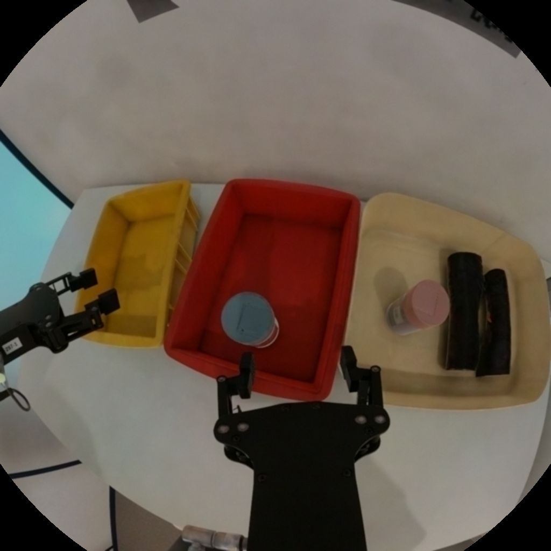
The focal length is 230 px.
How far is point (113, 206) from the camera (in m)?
0.332
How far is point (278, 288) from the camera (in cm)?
30.5
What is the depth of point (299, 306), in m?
0.294
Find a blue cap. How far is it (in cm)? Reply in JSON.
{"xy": [249, 316], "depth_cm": 21.2}
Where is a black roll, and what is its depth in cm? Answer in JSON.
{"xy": [466, 357], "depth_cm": 20.2}
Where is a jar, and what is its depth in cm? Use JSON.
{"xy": [398, 317], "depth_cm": 23.6}
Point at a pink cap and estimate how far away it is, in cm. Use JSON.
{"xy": [429, 313], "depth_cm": 19.4}
